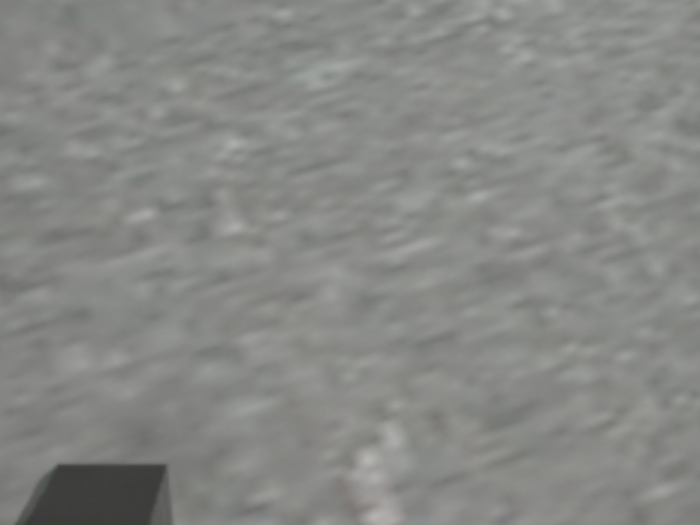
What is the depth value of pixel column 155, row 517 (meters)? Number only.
0.08

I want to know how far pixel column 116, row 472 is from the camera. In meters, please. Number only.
0.09

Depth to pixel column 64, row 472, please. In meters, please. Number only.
0.09

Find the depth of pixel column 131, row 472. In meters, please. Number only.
0.09

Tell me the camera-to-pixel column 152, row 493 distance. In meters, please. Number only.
0.09

